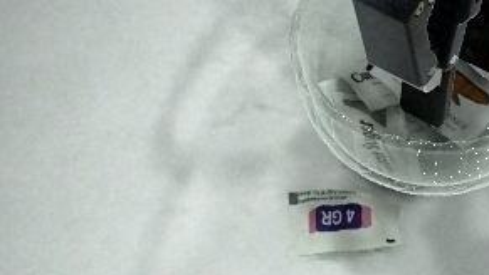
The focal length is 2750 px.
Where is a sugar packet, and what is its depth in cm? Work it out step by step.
Position in the image: (370, 230)
Endpoints: (289, 223), (398, 223)
Apparent size = 398 - 289 = 109 px
True size ~ 4.6 cm
Distance from the camera = focal length * true size / apparent size = 2750 * 4.6 / 109 = 116.1 cm
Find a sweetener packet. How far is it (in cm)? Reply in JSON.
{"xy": [367, 81], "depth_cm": 118.3}
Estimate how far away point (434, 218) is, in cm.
116.3
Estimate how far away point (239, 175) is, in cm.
117.4
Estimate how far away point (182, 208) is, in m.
1.16
